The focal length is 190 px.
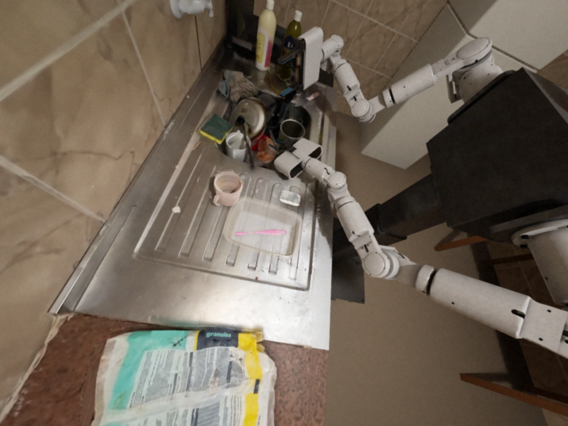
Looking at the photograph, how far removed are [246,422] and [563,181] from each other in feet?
2.472

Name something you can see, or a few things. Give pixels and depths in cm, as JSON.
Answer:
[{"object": "clear rectangular plastic container", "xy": [246, 208], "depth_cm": 60.9}, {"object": "beige-pink cup", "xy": [231, 192], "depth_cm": 64.0}, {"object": "cream bottle", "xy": [263, 61], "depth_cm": 93.5}, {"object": "grey rag", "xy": [243, 84], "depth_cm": 81.1}]

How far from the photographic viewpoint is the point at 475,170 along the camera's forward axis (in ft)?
1.473

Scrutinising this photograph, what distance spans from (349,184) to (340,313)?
1243mm

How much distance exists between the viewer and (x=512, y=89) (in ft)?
1.377

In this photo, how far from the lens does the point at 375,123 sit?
2112mm

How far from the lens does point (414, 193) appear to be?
0.636m

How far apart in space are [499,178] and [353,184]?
167.0cm

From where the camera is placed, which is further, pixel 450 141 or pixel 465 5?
pixel 465 5

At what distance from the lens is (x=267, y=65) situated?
957 millimetres

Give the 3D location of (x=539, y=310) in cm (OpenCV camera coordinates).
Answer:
(40.6, 15.5, 29.7)

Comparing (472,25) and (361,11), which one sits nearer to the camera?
(472,25)

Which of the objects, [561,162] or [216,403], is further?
[216,403]

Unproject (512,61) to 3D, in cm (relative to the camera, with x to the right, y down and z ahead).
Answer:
(161.9, -107.4, 132.8)

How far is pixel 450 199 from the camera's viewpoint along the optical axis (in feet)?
1.606

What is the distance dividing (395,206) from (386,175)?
1775 mm

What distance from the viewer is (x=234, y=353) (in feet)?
1.444

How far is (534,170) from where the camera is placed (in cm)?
35.0
